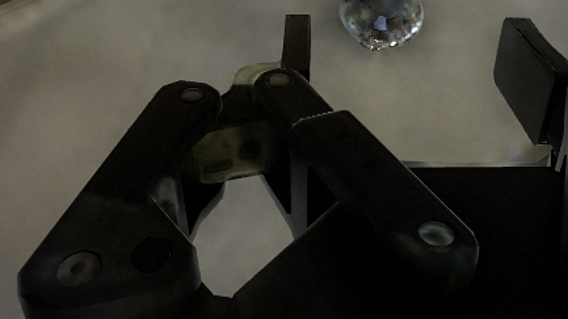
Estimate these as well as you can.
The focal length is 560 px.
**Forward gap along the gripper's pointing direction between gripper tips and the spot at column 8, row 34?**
Still 3.7 cm.

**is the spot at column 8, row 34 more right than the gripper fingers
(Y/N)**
N

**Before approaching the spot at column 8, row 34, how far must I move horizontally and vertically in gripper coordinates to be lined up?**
It's 14.0 cm to the left and 1.3 cm down.

